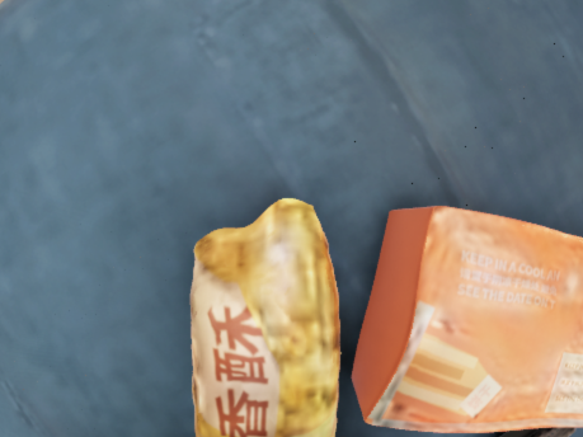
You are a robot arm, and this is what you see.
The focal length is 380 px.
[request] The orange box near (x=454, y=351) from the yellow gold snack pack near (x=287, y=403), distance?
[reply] 6.2 centimetres
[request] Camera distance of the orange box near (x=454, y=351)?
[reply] 12.6 centimetres
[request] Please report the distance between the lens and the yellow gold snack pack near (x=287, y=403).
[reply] 12.1 centimetres
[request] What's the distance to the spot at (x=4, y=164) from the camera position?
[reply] 17.1 centimetres
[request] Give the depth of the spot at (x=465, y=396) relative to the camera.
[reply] 12.6 centimetres
